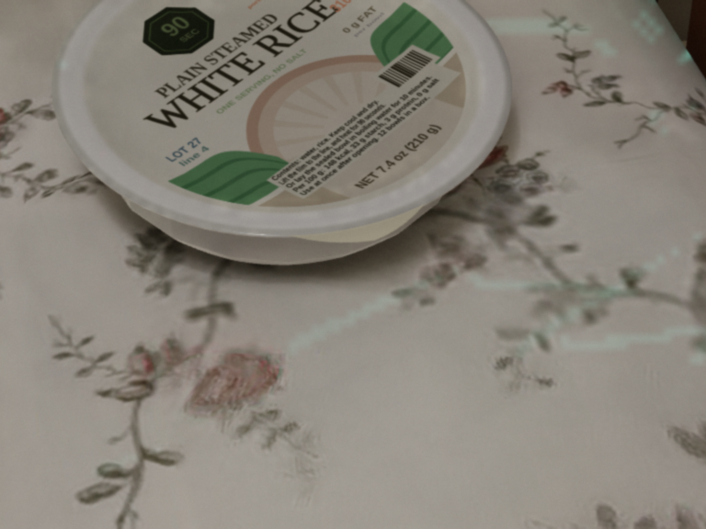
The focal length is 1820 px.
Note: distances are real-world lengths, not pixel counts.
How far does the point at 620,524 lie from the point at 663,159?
5.65 inches

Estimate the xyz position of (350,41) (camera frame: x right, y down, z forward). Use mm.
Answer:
(-1, -69, 567)

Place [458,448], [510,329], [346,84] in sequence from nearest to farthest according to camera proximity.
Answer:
[458,448] → [510,329] → [346,84]

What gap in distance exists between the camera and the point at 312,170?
52.5 centimetres

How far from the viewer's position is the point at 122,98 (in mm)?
544

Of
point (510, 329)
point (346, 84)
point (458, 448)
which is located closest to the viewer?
point (458, 448)

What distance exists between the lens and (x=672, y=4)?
1.59 metres

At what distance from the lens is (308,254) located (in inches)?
20.58

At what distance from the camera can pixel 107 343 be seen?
0.52 metres

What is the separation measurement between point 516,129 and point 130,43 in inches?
4.90

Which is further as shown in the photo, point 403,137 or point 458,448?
point 403,137

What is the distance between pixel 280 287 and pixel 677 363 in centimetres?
11.6

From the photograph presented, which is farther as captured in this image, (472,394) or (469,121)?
(469,121)

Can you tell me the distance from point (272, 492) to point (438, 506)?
43mm

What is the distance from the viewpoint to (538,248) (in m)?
0.54

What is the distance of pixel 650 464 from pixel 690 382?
33mm

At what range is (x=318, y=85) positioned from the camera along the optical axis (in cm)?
55.2

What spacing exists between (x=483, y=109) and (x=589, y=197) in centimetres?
4.6

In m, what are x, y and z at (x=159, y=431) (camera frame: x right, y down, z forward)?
(-0.053, 0.045, 0.495)

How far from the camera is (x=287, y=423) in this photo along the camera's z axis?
0.49 metres

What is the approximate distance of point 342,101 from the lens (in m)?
0.55

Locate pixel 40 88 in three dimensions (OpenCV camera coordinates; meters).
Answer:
(-0.102, -0.058, 0.596)

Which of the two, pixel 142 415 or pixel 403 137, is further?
pixel 403 137
